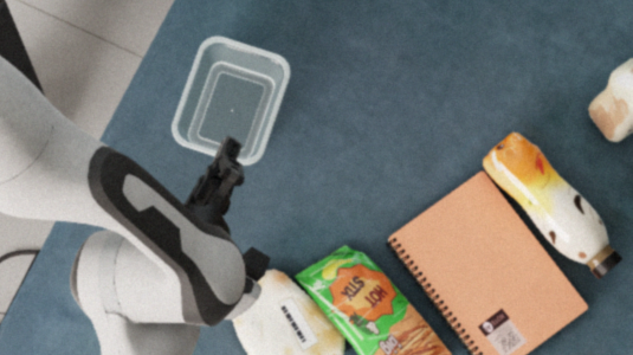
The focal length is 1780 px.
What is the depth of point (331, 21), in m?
2.234
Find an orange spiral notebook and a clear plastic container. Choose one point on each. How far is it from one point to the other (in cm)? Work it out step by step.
Orange spiral notebook: at (514, 315), depth: about 212.9 cm
Clear plastic container: at (223, 71), depth: about 221.4 cm
Gap in the image plane: about 45.8 cm
Depth gap = 221.4 - 212.9 = 8.5 cm
Distance = sqrt(gap in the image plane^2 + depth gap^2) = sqrt(45.8^2 + 8.5^2) = 46.6 cm
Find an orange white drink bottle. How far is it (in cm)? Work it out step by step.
Location: (560, 207)
Edges: (498, 144), (603, 260)
Apparent span = sqrt((603 - 498)^2 + (260 - 144)^2) = 156 px
Actual span: about 18.5 cm
Distance from the camera = focal length * actual span / apparent span = 1780 * 18.5 / 156 = 211.1 cm
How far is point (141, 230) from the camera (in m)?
1.681
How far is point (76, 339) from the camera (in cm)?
213.6
